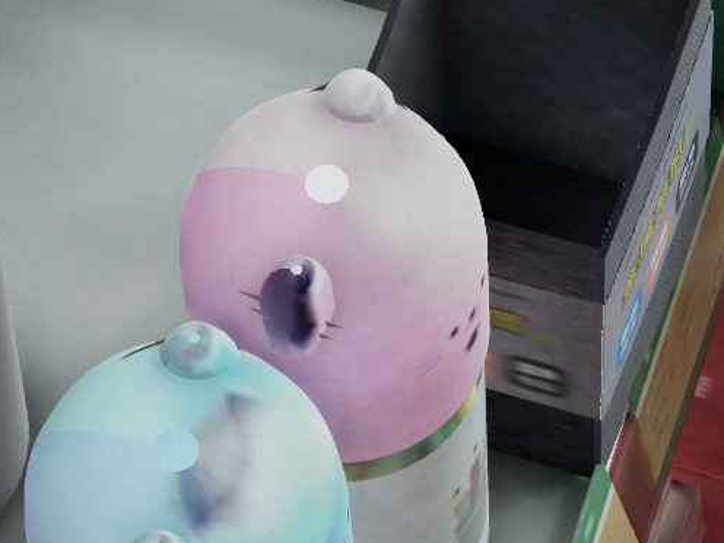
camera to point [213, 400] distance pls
89.2 cm

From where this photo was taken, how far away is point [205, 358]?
89.3 cm

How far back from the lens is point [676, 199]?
104.2 cm

